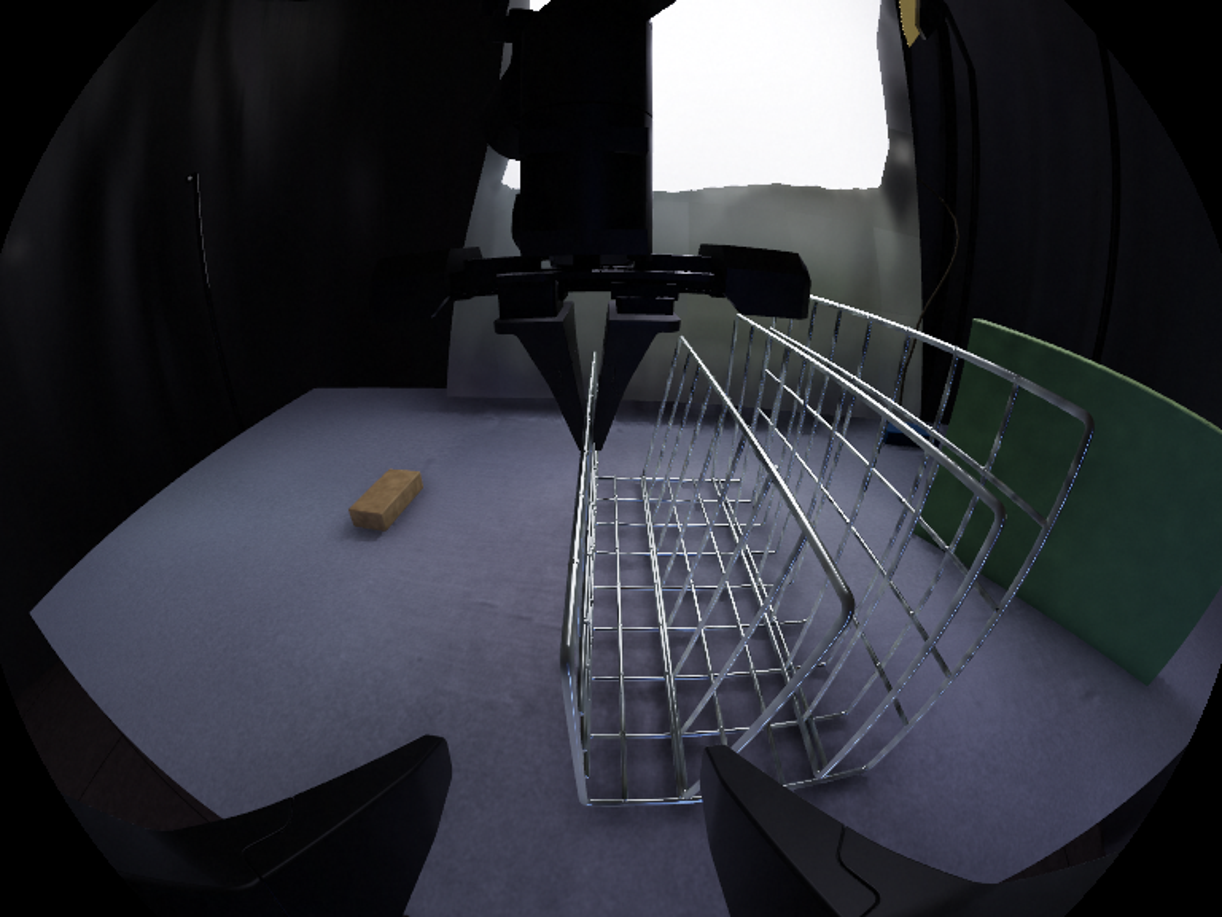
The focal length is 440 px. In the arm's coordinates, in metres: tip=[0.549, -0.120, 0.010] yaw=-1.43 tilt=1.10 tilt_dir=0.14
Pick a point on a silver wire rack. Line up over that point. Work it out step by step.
Silver wire rack: pixel (572, 631)
Going straight down, the gripper lands at: (588, 852)
Offset right in the image ≈ -0.001 m
Offset up in the image ≈ 0.024 m
Image right, in the arm's axes = (cos(yaw), sin(yaw)) = (cos(-1.43), sin(-1.43)) = (0.140, -0.990)
Image up, in the arm's axes = (-sin(yaw), cos(yaw)) = (0.990, 0.140)
Move = offset right × image right + offset up × image up = -0.001 × (0.140, -0.990) + 0.024 × (0.990, 0.140) = (0.024, 0.004) m
Target = tip + move = (0.549, -0.120) + (0.024, 0.004) = (0.573, -0.116) m
Length of the move = √(0.024² + 0.004²) = 0.024 m
Lined up before moving (within 0.02 m)? 0.024 ≥ 0.02, so no
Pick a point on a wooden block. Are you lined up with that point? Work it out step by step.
Wooden block: pixel (384, 495)
Going straight down, the gripper lands at: (588, 852)
Offset right in the image ≈ -0.153 m
Offset up in the image ≈ 0.205 m
Image right, in the arm's axes = (cos(yaw), sin(yaw)) = (cos(-1.43), sin(-1.43)) = (0.140, -0.990)
Image up, in the arm's axes = (-sin(yaw), cos(yaw)) = (0.990, 0.140)
Move = offset right × image right + offset up × image up = -0.153 × (0.140, -0.990) + 0.205 × (0.990, 0.140) = (0.182, 0.180) m
Target = tip + move = (0.549, -0.120) + (0.182, 0.180) = (0.731, 0.060) m
Length of the move = √(0.182² + 0.180²) = 0.256 m
Lined up (within 0.02 m)? 0.256 ≥ 0.02, so no
